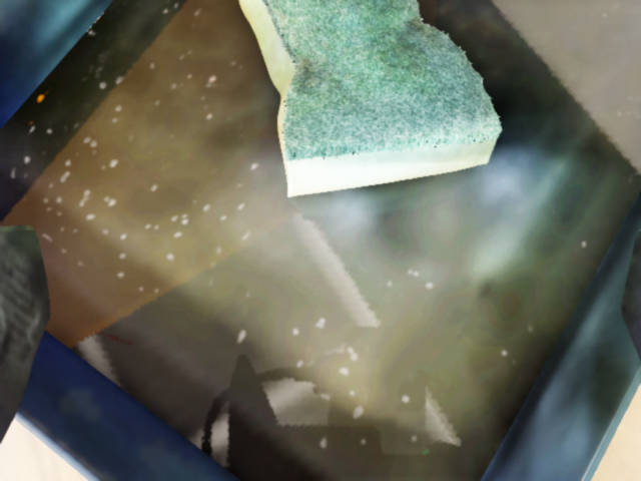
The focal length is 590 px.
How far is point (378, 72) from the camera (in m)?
0.152
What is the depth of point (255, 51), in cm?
18.2
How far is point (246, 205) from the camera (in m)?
0.167
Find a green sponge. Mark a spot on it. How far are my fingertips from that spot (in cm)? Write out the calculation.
Where the fingertips would meet: at (338, 279), depth ≈ 8.6 cm
Green sponge: at (387, 121), depth ≈ 14.3 cm
Forward = object depth - fingertip depth = 14.3 - 8.6 = 5.7 cm
Right of the fingertips ≈ 1.3 cm
Down from the fingertips ≈ -3.4 cm
Distance = sqrt(forward^2 + right^2 + down^2) = sqrt(5.7^2 + 1.3^2 + (-3.4)^2) = 6.8 cm
